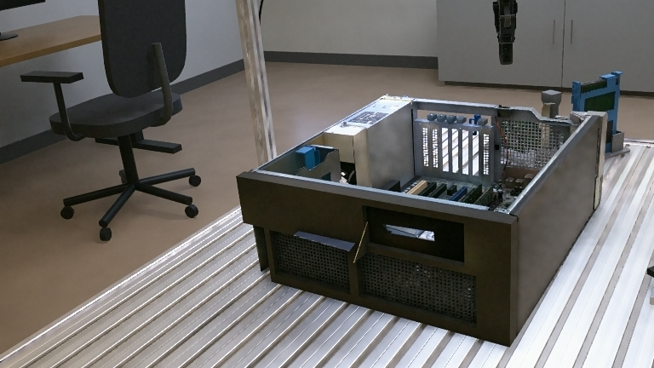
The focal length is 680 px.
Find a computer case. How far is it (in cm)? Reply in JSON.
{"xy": [329, 244], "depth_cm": 91.9}
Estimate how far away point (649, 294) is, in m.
0.921
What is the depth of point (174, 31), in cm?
278.2
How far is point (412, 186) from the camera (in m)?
1.268
